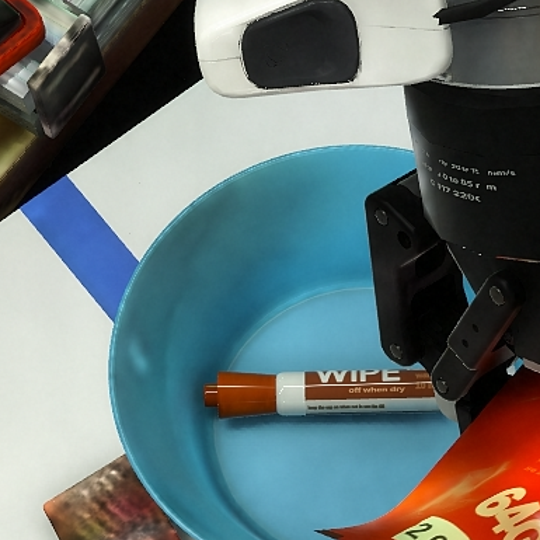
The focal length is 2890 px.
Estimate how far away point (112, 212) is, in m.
1.162
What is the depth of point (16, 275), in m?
1.152
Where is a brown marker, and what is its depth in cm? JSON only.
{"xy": [392, 390], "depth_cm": 110.9}
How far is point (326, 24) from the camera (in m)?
0.730
